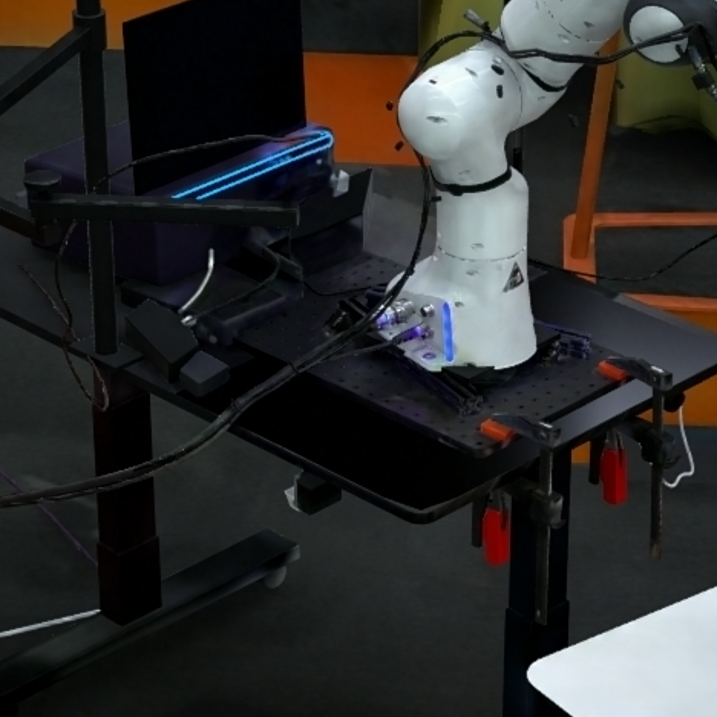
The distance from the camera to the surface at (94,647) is 14.0 feet.
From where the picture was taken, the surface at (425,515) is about 10.9 feet away.
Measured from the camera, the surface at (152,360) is 11.9 feet away.
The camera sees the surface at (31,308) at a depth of 12.4 feet.
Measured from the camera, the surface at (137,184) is 12.3 feet away.
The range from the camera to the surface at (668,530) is 15.5 feet.
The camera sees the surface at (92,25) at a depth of 11.3 feet.
